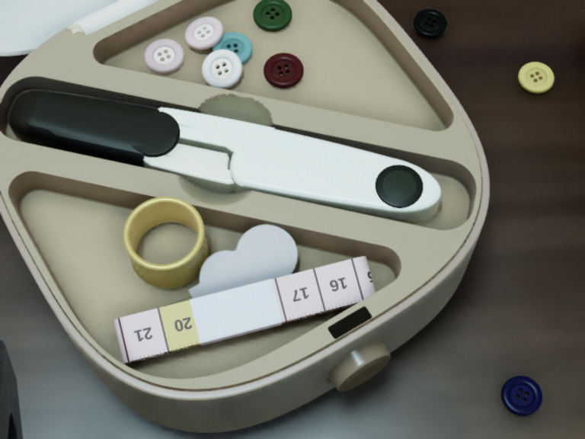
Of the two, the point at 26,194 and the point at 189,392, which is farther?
the point at 26,194

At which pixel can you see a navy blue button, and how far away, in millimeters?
(531,405), 280 millimeters

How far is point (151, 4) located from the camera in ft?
0.947

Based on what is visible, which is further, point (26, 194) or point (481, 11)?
point (481, 11)

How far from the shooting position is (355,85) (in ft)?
0.944

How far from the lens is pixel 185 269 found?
255mm

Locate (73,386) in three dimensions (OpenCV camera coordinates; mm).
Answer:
(-60, 46, 287)

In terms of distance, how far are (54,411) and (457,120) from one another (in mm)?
133

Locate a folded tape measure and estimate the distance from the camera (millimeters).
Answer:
(298, 302), 253 millimeters

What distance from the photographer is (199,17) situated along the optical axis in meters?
0.298

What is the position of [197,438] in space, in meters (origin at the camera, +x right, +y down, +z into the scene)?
(-0.025, 0.059, 0.280)

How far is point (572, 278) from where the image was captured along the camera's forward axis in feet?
0.981

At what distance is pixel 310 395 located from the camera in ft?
0.879

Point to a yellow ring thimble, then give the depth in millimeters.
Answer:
(165,206), 262 millimeters

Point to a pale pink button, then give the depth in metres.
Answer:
(202, 34), 0.292 metres

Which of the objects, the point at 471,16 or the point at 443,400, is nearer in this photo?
the point at 443,400

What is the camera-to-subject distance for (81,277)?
26.4 cm

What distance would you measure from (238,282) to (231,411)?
3.2 cm

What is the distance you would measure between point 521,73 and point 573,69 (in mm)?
18

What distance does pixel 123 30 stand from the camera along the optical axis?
0.939 feet

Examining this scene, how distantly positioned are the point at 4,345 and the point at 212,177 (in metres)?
0.078

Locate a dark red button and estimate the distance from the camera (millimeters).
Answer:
[295, 75], 287 millimeters
